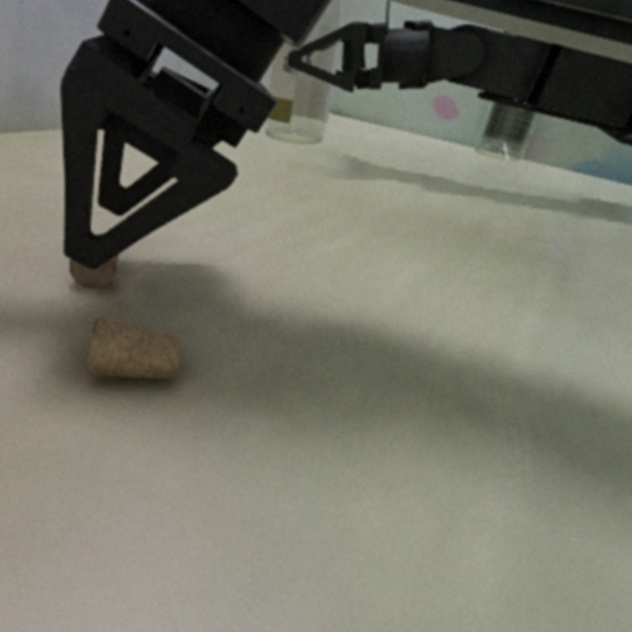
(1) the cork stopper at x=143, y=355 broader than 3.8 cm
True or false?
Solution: false
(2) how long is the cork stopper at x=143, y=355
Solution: I'd guess 3.3 cm.
